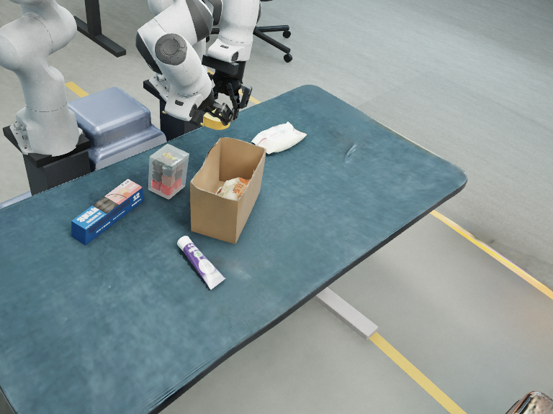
| range the biscuit box at (x=122, y=198) to the cardboard box at (x=227, y=153) | 0.3 m |
| camera proximity the white wet wipes pack vs the clear plastic box at (x=171, y=185) | the clear plastic box |
| the cardboard box at (x=227, y=153) or the toothpaste tube at (x=210, y=279) farther away | the cardboard box |
| the biscuit box at (x=122, y=198) observed depth | 1.5 m |
| the biscuit box at (x=122, y=198) major axis length | 0.2 m |
